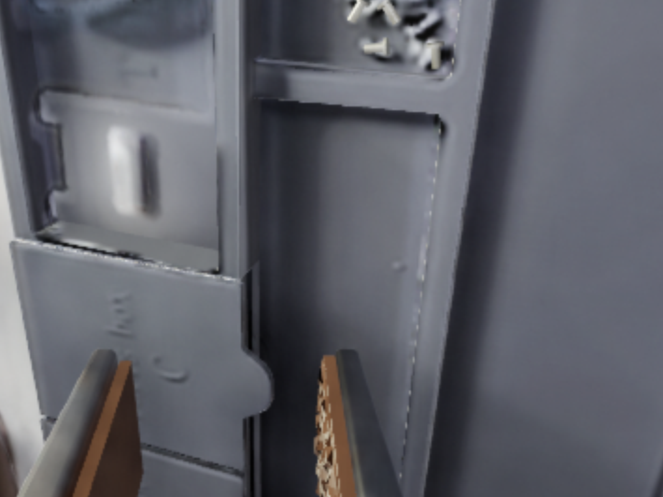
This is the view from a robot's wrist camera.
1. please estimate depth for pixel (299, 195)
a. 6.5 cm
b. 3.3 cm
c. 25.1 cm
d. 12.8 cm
d
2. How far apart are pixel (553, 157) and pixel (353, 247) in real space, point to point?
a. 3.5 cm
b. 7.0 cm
a
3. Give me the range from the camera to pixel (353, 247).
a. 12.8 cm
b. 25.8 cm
a
